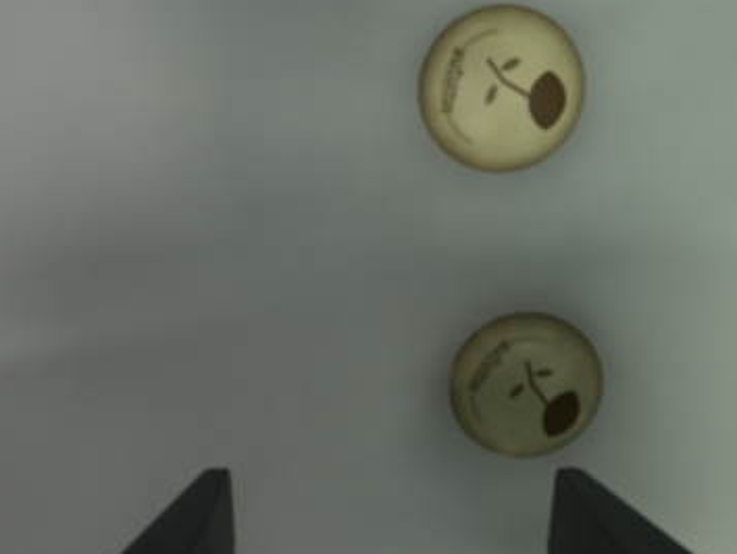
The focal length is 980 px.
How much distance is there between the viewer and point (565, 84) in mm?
144

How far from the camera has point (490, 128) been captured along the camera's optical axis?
145 mm

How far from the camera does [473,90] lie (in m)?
0.143

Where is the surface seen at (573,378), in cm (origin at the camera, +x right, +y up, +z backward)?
(3.3, -1.6, -15.6)

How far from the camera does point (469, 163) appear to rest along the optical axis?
148 millimetres

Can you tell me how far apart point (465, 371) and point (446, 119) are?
4.0 centimetres

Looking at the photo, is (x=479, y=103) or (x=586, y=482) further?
(x=479, y=103)

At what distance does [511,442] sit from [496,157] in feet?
0.153

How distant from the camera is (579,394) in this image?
6.18 inches

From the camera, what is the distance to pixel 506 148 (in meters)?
0.146

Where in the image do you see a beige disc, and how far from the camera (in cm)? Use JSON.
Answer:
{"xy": [502, 86], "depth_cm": 14.3}

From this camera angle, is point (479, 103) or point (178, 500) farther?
point (479, 103)

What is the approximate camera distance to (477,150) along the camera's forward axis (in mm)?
146

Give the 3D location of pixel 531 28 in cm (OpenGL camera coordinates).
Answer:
(2.4, 3.6, -14.2)

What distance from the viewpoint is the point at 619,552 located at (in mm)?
93

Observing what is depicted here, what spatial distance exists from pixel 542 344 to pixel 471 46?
0.048 metres
